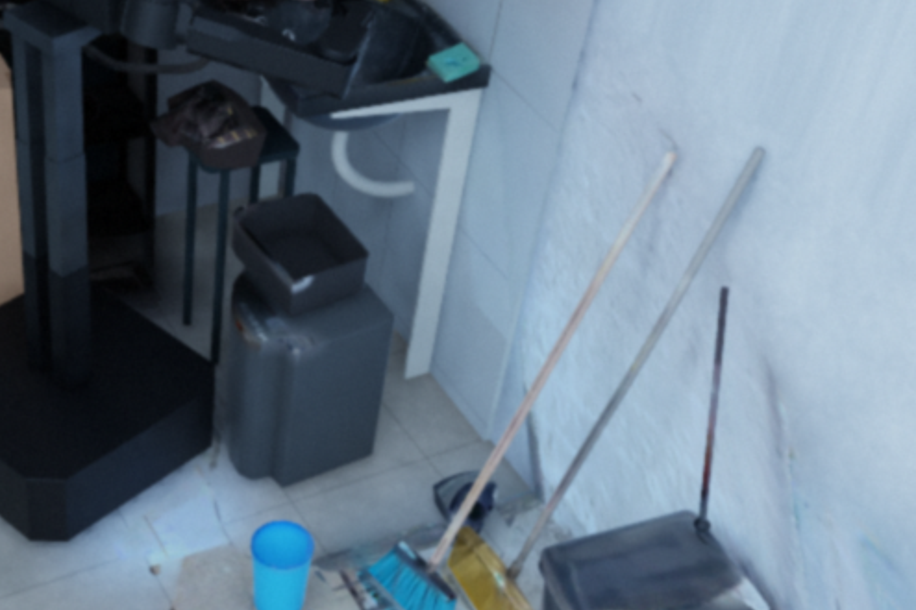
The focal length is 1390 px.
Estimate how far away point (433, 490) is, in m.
3.61
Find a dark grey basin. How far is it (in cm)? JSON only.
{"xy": [282, 241], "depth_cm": 359.3}
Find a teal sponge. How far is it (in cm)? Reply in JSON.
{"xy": [452, 69], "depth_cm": 328.7}
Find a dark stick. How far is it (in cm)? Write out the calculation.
Location: (704, 524)
Edges: (701, 532), (720, 290)
Size in the image = sqrt((720 - 701)^2 + (532 - 290)^2) = 243 px
Real size ≈ 51.0 cm
Depth = focal length * real size / size in the image = 1390 * 51.0 / 243 = 291.7 cm
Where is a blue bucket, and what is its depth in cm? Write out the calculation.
Location: (282, 553)
Edges: (253, 570), (309, 570)
Size in the image = 309 - 253 = 56 px
Real size ≈ 12.7 cm
Depth = focal length * real size / size in the image = 1390 * 12.7 / 56 = 315.2 cm
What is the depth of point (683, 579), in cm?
281.2
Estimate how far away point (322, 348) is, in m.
3.33
